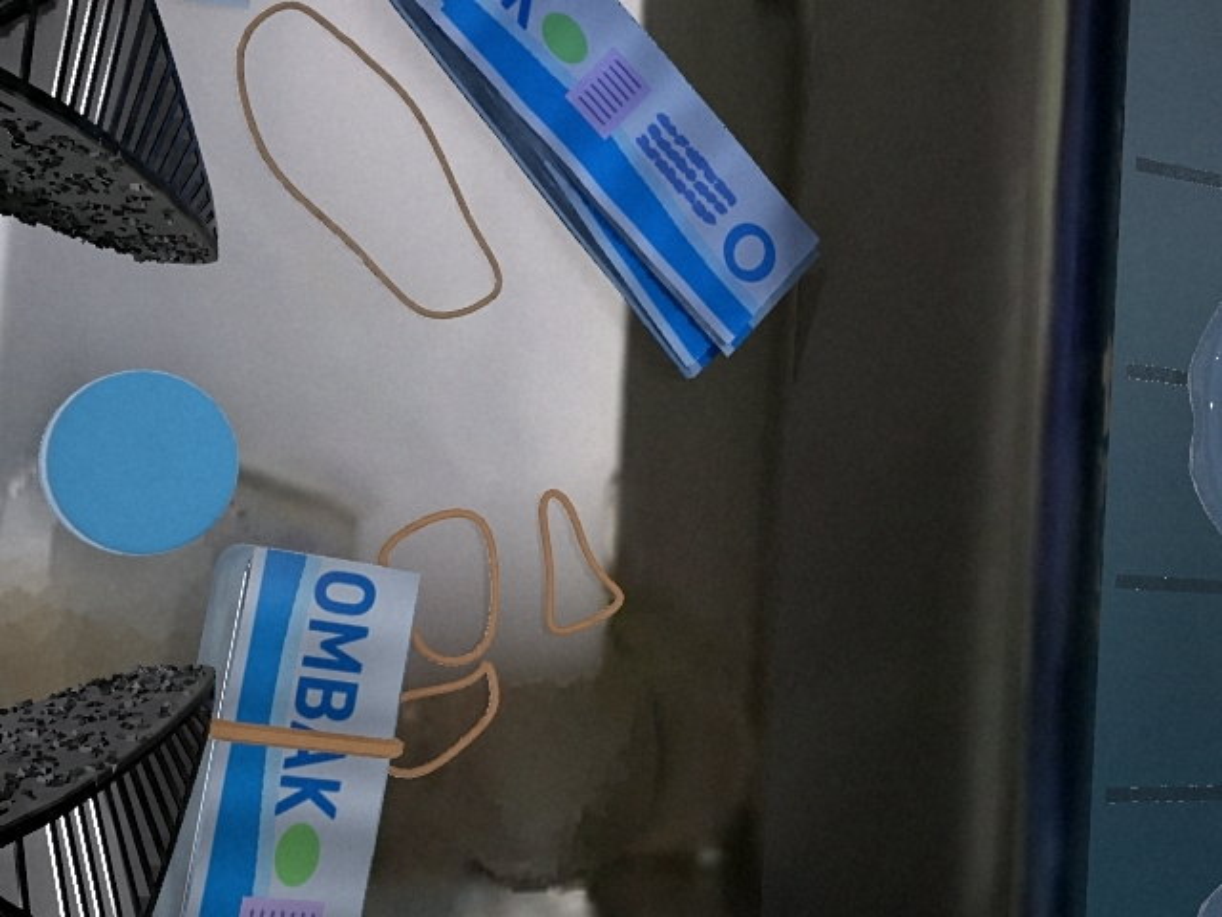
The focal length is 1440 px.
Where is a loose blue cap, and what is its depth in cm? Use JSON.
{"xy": [107, 469], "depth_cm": 24.8}
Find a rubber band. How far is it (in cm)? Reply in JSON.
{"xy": [432, 138], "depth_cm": 28.8}
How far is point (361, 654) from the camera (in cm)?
24.8
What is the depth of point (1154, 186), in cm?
26.5
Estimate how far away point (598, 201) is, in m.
0.29
